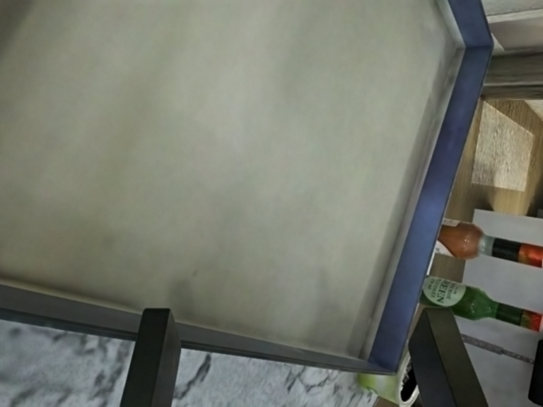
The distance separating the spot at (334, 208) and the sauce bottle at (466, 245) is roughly 35.9 cm.
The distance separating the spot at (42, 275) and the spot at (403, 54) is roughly 25.8 cm.
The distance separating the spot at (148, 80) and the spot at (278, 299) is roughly 13.2 cm.
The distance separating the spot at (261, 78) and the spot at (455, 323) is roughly 13.2 cm.
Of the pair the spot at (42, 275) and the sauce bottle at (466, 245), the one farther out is the sauce bottle at (466, 245).
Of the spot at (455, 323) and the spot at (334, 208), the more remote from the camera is the spot at (334, 208).
